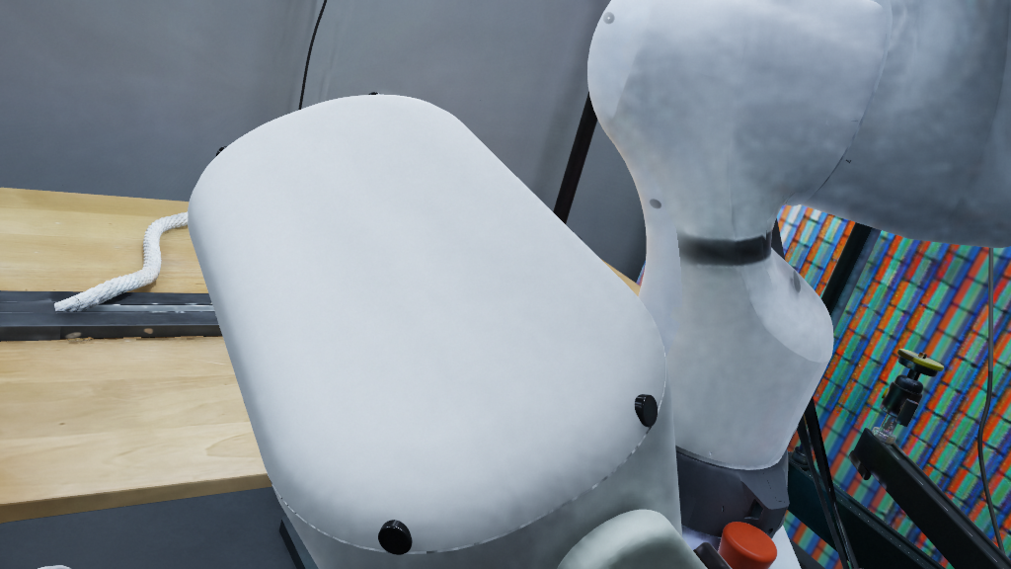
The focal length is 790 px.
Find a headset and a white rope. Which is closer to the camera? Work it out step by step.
Headset: pixel (463, 431), depth: about 15.5 cm
White rope: pixel (80, 305), depth: about 73.6 cm
Comparison: 15.5 < 73.6
Closer to the camera: headset
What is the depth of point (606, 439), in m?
0.15
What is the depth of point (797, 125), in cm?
36.7
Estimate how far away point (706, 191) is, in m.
0.39
